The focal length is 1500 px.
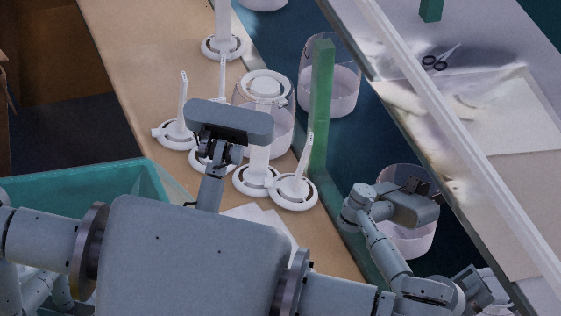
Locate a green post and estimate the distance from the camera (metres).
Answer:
(322, 103), 3.383 metres

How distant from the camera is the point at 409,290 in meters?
2.371

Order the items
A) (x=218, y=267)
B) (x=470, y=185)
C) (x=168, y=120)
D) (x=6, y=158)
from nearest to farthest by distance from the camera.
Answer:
(x=218, y=267), (x=470, y=185), (x=168, y=120), (x=6, y=158)

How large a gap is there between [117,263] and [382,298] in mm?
425

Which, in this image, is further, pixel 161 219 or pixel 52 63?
pixel 52 63

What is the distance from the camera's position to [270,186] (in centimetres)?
346.0

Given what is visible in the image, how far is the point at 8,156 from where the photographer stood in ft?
12.771

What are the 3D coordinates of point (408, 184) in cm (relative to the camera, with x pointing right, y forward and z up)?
(27.3, 318.3, -5.7)

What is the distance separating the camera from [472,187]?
9.502ft

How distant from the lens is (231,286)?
234.5 centimetres

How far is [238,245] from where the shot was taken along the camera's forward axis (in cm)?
235.2

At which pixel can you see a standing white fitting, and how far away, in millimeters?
(254,184), 3482 millimeters

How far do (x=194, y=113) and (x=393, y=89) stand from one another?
2.473 ft

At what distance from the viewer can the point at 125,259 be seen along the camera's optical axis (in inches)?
93.26

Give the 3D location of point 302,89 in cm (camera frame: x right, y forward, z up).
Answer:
(5.6, 371.7, 16.9)

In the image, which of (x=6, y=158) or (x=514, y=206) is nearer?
(x=514, y=206)

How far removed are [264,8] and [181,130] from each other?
24.52 inches

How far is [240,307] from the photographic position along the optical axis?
92.25 inches

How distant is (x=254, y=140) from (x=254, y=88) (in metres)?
1.039
